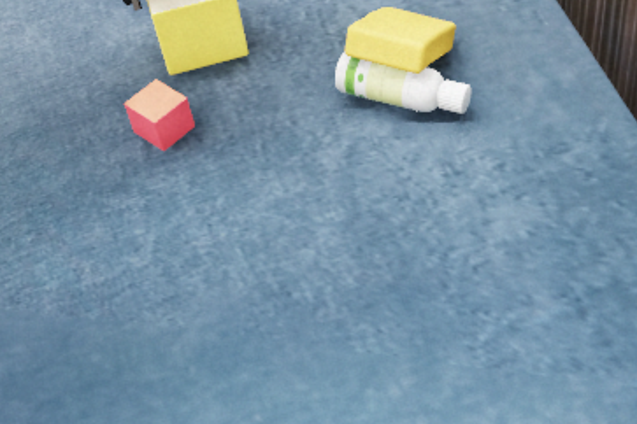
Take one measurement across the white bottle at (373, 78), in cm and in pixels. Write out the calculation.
Real size: about 9.1 cm
Endpoints: (335, 70), (438, 92)
Size in pixels = sqrt((438 - 335)^2 + (92 - 70)^2) = 105 px
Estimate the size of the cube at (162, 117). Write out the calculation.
Real size: about 5.0 cm
Endpoints: (141, 91), (179, 138)
Size in pixels = sqrt((179 - 141)^2 + (138 - 91)^2) = 60 px
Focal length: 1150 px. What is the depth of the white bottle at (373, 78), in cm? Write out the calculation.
Distance = focal length * real size / size in pixels = 1150 * 9.1 / 105 = 99.7 cm
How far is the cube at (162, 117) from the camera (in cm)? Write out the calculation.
Distance = focal length * real size / size in pixels = 1150 * 5.0 / 60 = 95.8 cm
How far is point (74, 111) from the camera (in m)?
0.995
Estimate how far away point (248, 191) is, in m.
0.929
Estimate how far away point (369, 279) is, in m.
0.870
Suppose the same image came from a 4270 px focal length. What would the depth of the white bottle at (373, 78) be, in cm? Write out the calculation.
Distance = focal length * real size / size in pixels = 4270 * 9.1 / 105 = 370.1 cm
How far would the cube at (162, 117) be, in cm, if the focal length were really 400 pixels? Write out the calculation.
Distance = focal length * real size / size in pixels = 400 * 5.0 / 60 = 33.3 cm
